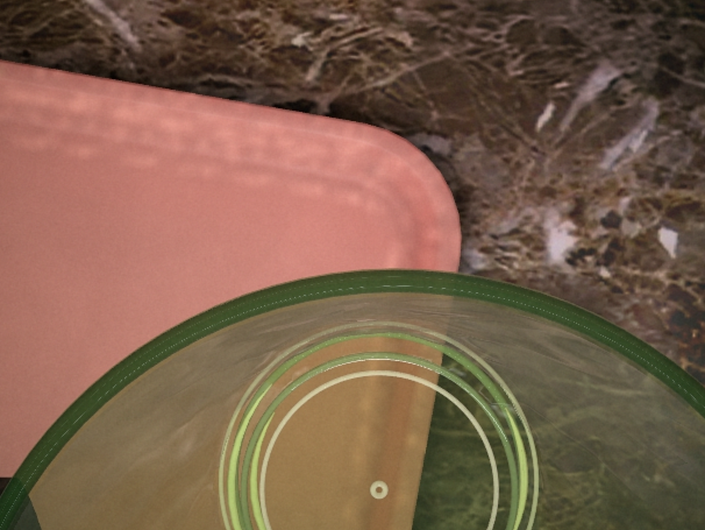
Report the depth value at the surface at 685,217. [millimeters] About 234 millimeters.
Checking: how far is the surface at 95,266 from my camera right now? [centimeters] About 23.6 centimeters.
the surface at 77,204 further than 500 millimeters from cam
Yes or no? No.
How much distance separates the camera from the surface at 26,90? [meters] About 0.226 meters.
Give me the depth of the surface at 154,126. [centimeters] About 23.0 centimeters.
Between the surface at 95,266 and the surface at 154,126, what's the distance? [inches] About 1.7 inches.
